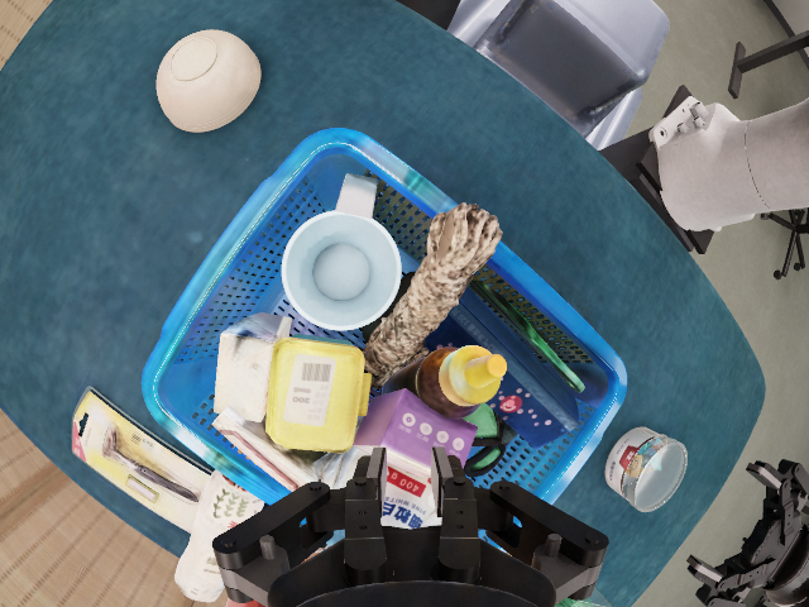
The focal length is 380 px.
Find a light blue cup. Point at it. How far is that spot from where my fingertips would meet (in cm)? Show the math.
Where the fingertips would meet: at (408, 468), depth ~ 18.5 cm
Light blue cup: at (341, 249), depth ~ 35.0 cm
Ahead = object depth - fingertip depth = 35.0 - 18.5 = 16.5 cm
Right of the fingertips ~ -6.0 cm
Down from the fingertips ~ -13.5 cm
Distance = sqrt(ahead**2 + right**2 + down**2) = sqrt(16.5**2 + (-6.0)**2 + (-13.5)**2) = 22.1 cm
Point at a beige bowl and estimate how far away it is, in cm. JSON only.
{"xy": [190, 99], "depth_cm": 27.8}
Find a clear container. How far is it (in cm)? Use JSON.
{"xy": [627, 449], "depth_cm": 40.0}
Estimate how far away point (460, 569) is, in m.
0.084
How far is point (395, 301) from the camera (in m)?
0.337
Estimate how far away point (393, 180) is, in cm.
25.9
